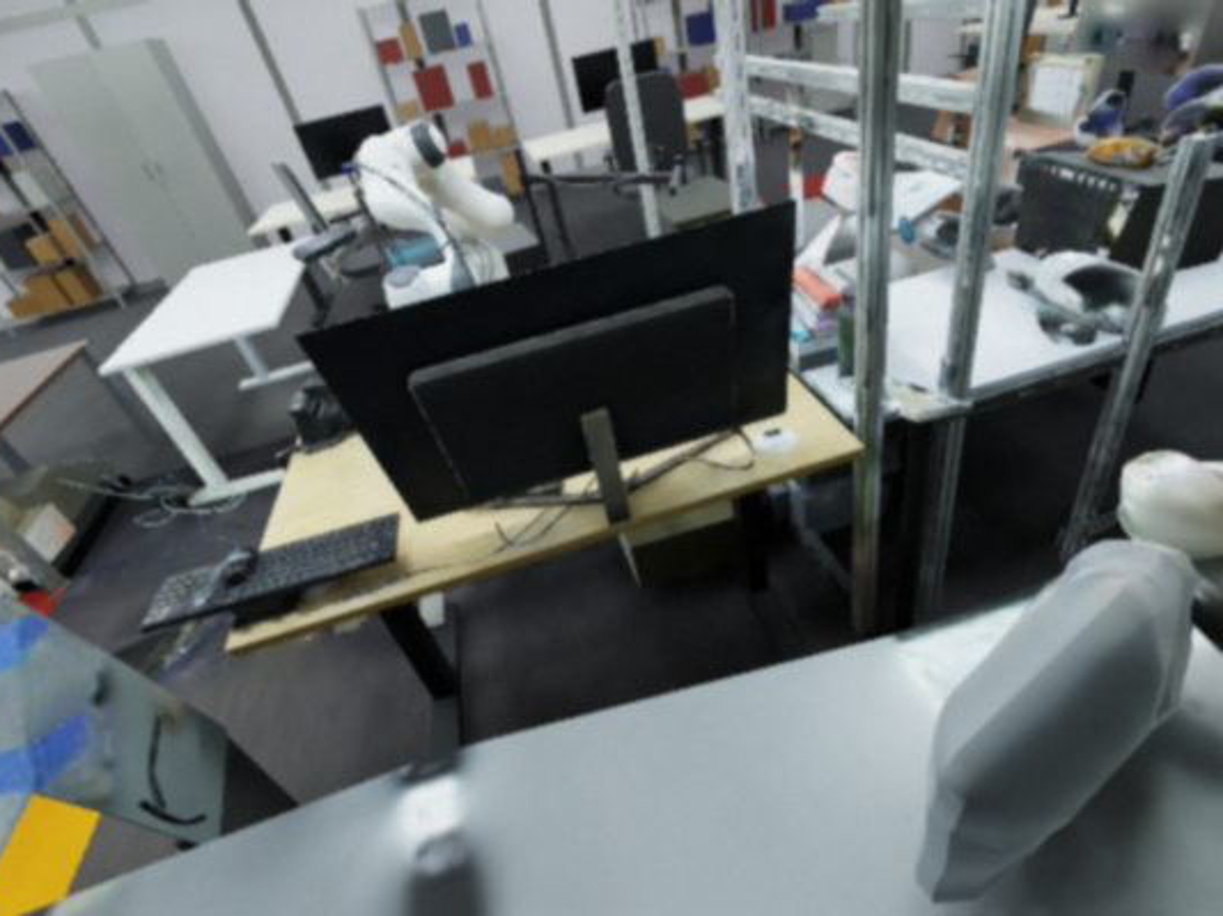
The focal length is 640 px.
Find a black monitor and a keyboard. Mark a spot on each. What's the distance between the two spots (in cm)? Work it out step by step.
Black monitor: at (453, 391), depth ≈ 94.3 cm
Keyboard: at (175, 591), depth ≈ 115.3 cm
Offset in the image plane ≈ 65.1 cm
Depth offset = 115.3 - 94.3 = 21.0 cm
Distance = sqrt(offset in the image plane^2 + depth offset^2) = sqrt(65.1^2 + 21.0^2) = 68.4 cm
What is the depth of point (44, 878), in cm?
164.9
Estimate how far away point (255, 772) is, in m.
1.383
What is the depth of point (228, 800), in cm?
127.2
